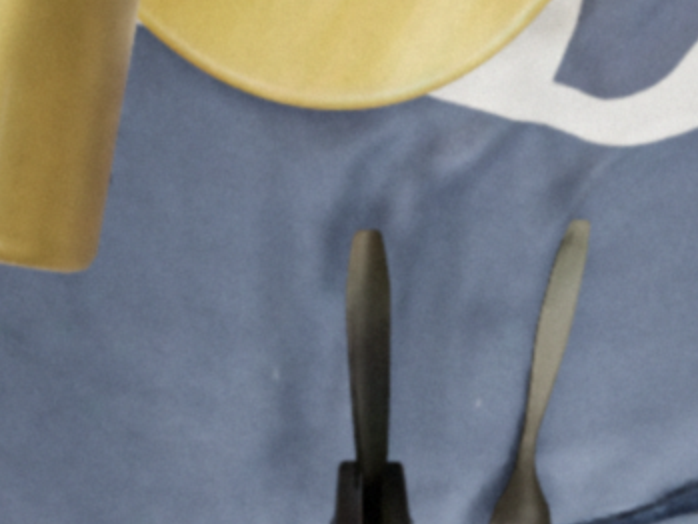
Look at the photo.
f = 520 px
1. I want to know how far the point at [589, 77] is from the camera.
Close to 0.174 metres.
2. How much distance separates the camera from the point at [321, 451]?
Its depth is about 0.217 metres.
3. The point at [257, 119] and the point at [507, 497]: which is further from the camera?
The point at [507, 497], it's more distant.
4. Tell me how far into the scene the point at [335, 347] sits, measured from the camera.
It's roughly 0.206 metres from the lens.
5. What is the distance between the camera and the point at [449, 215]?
I'd estimate 0.191 metres.
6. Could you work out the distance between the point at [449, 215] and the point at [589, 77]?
I'd say 0.063 metres.
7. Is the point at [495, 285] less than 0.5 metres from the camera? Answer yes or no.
yes
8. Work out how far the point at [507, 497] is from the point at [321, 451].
I'd say 0.082 metres.
